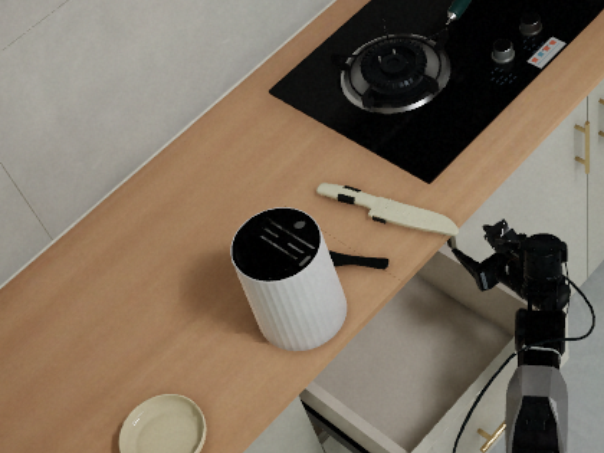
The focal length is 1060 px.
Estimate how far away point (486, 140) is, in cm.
195.4
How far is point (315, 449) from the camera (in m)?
1.904
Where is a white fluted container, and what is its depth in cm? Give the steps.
Position in the image: (296, 301)
Opposite edges: (263, 211), (314, 347)
Span in the image = √((314 - 263)² + (347 - 211)²) = 145 px
Actual span ≈ 24.1 cm
Depth = focal length · actual span / span in the image = 1060 · 24.1 / 145 = 176.2 cm
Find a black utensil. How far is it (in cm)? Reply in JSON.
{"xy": [342, 261], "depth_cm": 182.1}
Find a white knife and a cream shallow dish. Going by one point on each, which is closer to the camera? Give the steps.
White knife: pixel (347, 197), depth ≈ 190.7 cm
Cream shallow dish: pixel (167, 436), depth ≈ 168.8 cm
Comparison: 168.8 < 190.7
Closer to the camera: cream shallow dish
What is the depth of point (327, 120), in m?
2.043
